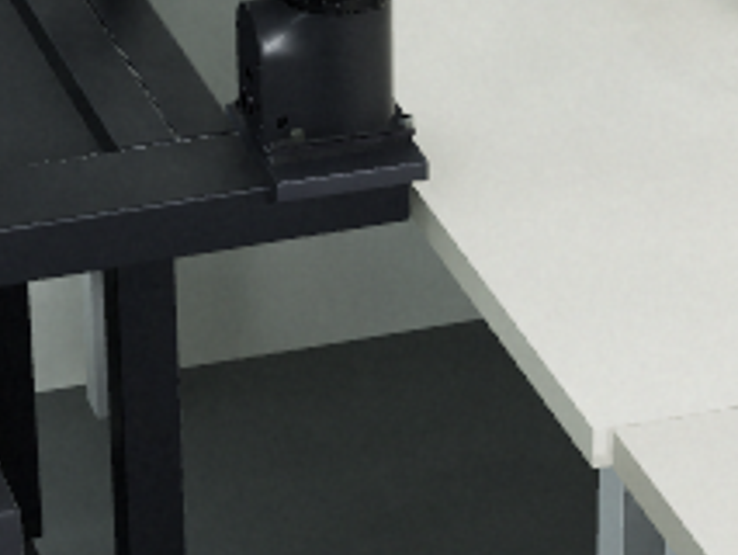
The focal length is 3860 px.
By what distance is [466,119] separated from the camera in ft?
8.078

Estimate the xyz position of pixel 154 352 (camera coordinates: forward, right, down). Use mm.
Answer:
(2492, -139, 48)

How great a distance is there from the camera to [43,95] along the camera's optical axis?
8.231ft

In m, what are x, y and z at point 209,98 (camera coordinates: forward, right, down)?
(2.455, -0.101, -0.114)

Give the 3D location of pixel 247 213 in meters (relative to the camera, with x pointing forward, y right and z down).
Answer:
(2.350, -0.074, -0.039)

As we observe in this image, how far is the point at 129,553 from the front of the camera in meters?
2.557

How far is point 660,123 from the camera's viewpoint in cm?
245.5

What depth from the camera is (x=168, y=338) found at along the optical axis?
98.04 inches

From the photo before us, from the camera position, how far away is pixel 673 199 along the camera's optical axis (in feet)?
7.749

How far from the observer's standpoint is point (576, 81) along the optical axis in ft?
8.234

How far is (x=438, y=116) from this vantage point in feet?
8.094

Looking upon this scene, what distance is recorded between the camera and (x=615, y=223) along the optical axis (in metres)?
2.335
